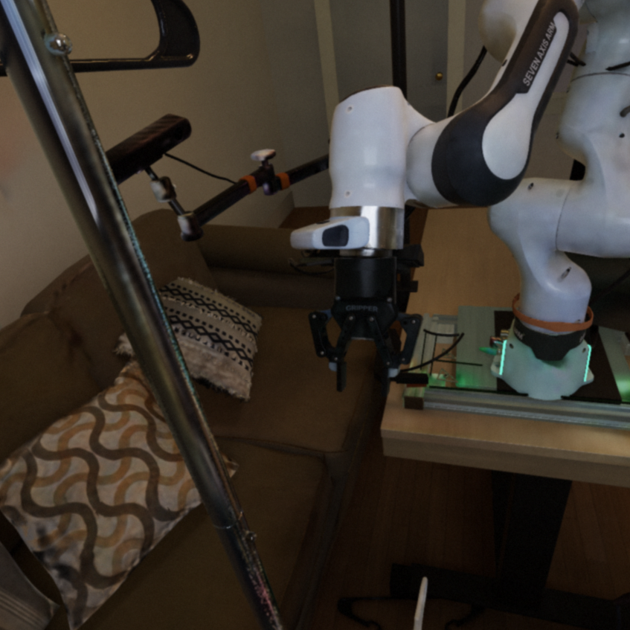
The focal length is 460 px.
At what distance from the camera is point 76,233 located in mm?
1870

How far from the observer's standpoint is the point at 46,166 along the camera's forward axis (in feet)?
5.666

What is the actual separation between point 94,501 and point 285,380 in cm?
67.2

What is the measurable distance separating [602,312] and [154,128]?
3.060 feet

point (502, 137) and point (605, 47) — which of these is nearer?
point (502, 137)

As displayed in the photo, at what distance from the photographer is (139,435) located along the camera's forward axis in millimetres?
1095

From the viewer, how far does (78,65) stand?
26.0cm

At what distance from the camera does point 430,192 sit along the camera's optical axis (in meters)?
0.521

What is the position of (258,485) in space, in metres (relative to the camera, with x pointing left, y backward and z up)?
(0.147, -1.195, -0.445)

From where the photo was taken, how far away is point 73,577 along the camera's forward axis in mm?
918

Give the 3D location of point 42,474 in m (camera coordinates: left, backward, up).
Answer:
(0.594, -1.002, -0.348)

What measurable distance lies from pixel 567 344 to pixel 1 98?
183.1 centimetres

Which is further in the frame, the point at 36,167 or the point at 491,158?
the point at 36,167

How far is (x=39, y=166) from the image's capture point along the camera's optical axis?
1.697 metres

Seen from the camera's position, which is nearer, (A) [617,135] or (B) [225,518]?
(B) [225,518]

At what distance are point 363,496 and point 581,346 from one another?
1025 mm

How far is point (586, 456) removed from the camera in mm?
813
